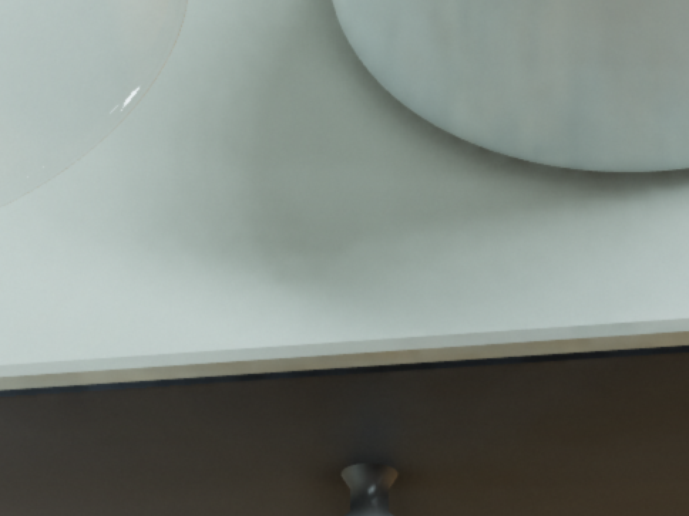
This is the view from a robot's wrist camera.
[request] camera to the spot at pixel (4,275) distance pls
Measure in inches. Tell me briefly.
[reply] The spot at pixel (4,275) sits 5.0in from the camera.
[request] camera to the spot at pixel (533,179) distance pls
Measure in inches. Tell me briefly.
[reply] The spot at pixel (533,179) sits 4.8in from the camera.
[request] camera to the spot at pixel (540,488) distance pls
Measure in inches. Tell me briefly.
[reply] The spot at pixel (540,488) sits 5.8in from the camera.
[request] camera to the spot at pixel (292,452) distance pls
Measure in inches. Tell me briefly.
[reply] The spot at pixel (292,452) sits 5.4in from the camera.
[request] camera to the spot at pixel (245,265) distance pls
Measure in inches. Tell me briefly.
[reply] The spot at pixel (245,265) sits 4.8in from the camera.
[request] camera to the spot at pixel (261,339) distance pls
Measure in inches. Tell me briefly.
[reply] The spot at pixel (261,339) sits 4.6in from the camera.
